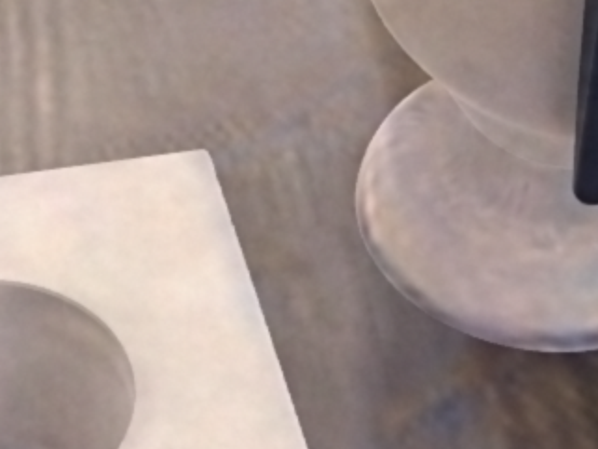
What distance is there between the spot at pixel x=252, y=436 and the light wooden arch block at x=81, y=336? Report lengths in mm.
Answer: 25 mm
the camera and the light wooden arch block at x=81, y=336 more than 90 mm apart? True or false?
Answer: true
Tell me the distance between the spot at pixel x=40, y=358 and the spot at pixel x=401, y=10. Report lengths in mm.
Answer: 56 mm
